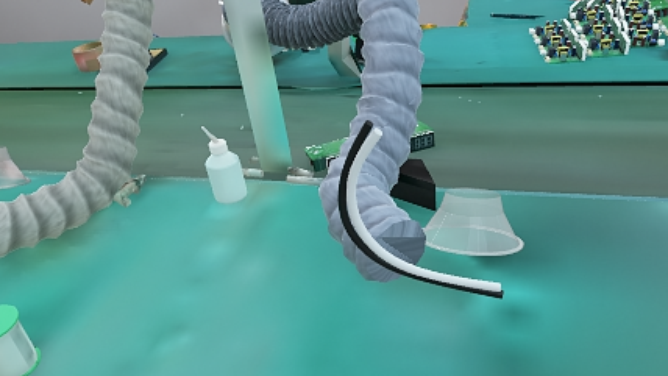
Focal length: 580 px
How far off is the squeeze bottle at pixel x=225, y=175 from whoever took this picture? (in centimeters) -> 84.9
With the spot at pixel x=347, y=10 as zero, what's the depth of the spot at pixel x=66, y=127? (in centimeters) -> 23.7
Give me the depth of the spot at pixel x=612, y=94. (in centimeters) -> 106.4
